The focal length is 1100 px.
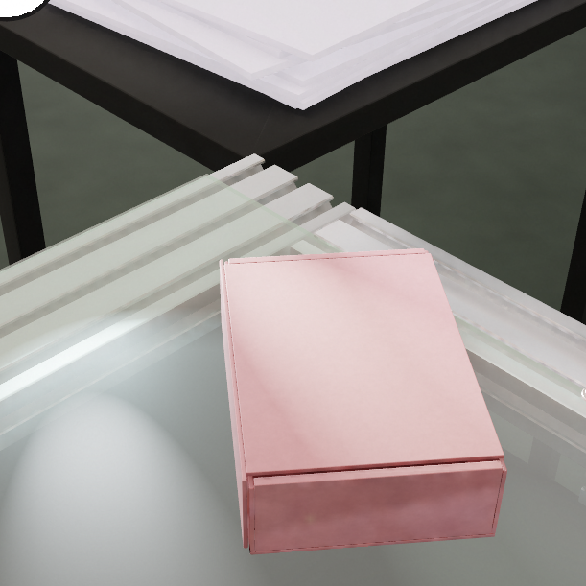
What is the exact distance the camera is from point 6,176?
1037 millimetres

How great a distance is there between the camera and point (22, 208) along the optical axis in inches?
41.92

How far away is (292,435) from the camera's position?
432 mm

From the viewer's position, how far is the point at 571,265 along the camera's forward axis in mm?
1268

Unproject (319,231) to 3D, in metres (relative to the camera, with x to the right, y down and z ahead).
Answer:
(0.015, -0.035, 0.629)

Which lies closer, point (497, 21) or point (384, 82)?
point (384, 82)

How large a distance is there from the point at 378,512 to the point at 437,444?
0.035m

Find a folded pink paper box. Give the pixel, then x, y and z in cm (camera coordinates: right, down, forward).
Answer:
(313, 376), at (0.8, 3.5, 46.1)

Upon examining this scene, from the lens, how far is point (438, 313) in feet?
1.631

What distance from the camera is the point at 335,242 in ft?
2.038

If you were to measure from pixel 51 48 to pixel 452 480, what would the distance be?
0.574 meters

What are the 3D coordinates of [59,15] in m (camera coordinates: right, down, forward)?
(-0.193, -0.229, 0.917)

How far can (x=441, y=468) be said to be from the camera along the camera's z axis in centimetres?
42.1

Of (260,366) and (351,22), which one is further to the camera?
(351,22)

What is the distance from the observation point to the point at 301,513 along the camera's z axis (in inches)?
16.69

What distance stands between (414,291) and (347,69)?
0.332m

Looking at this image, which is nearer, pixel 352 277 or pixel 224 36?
pixel 352 277

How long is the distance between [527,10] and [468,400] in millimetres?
576
